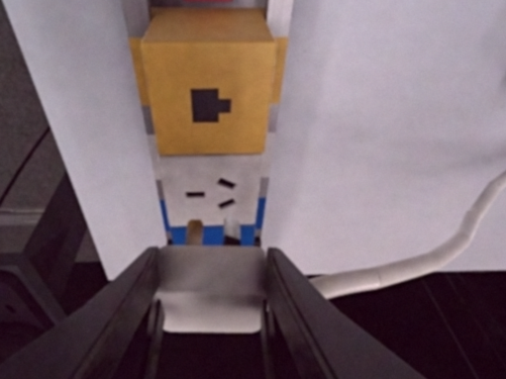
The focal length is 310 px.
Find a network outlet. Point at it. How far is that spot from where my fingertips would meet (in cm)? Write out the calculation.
Where the fingertips would meet: pixel (210, 266), depth ≈ 9.6 cm
Network outlet: pixel (210, 53), depth ≈ 9.9 cm
Forward = object depth - fingertip depth = 9.9 - 9.6 = 0.3 cm
Right of the fingertips ≈ 0.0 cm
Down from the fingertips ≈ -6.7 cm
Total distance = √(forward² + right² + down²) = √(0.3² + 0.0² + (-6.7)²) = 6.7 cm
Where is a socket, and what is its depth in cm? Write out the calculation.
Pixel: (191, 178)
Edge pixels: (163, 189), (259, 189)
Size in the image = 259 - 163 = 96 px
Real size ≈ 4.3 cm
Distance from the camera = focal length × real size / size in the image = 310 × 4.3 / 96 = 13.9 cm
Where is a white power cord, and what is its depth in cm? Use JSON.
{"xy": [330, 282], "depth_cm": 10.4}
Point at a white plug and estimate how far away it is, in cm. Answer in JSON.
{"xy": [198, 286], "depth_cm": 8.8}
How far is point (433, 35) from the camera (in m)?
0.15
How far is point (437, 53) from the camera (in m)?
0.16
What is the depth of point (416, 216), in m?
0.24
